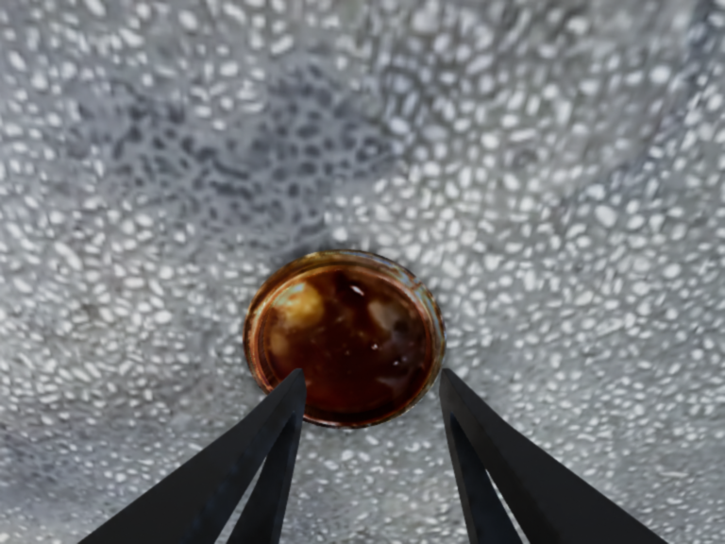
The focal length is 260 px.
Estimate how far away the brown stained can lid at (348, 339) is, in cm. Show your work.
Actual size ≈ 10.7 cm
Edge pixels: (264, 281), (426, 394)
Apparent size = sqrt((426 - 264)^2 + (394 - 281)^2) = 198 px
Distance = focal length * actual size / apparent size = 260 * 10.7 / 198 = 14.1 cm
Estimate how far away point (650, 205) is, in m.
0.121
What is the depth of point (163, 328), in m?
0.140
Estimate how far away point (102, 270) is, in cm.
13.1
